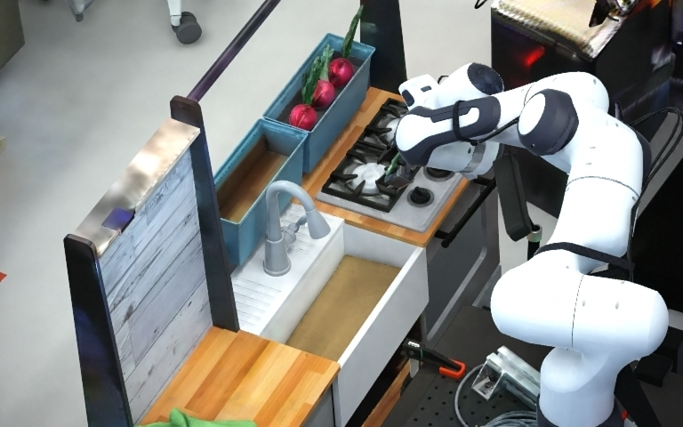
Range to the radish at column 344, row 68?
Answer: 4.67 m
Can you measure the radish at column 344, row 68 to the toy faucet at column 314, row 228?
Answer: 0.42 m
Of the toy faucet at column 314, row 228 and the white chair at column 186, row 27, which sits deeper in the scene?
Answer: the white chair
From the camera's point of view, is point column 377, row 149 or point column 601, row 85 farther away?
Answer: point column 377, row 149
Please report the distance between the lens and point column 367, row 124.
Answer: 4.74 m
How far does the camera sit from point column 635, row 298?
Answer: 3.62 m
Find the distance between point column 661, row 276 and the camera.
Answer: 5.13 m
